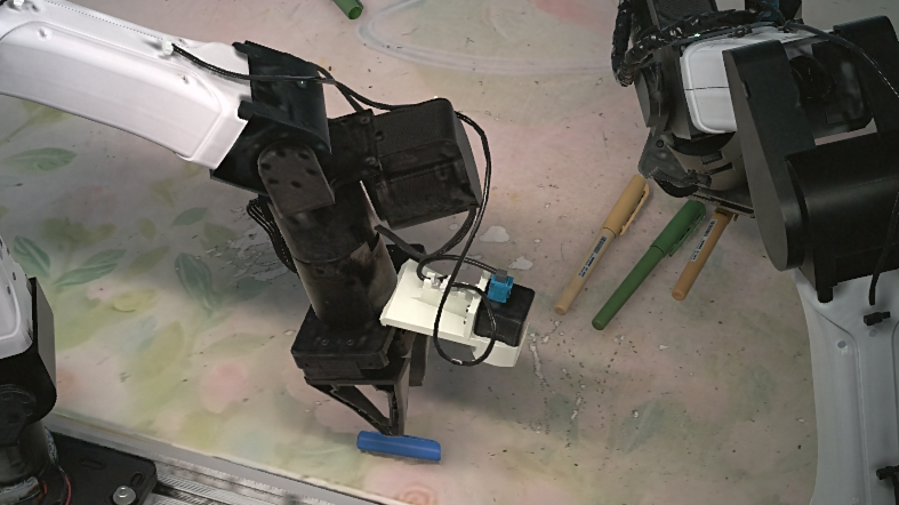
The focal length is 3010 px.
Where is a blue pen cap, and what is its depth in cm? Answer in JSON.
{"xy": [430, 448], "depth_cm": 203.0}
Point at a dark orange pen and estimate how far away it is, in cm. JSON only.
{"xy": [696, 262], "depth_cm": 205.6}
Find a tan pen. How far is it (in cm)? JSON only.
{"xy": [591, 257], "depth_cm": 213.6}
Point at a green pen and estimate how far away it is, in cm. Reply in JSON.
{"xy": [610, 307], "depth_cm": 210.3}
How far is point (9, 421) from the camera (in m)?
1.957
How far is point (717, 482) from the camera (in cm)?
199.9
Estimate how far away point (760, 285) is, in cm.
211.5
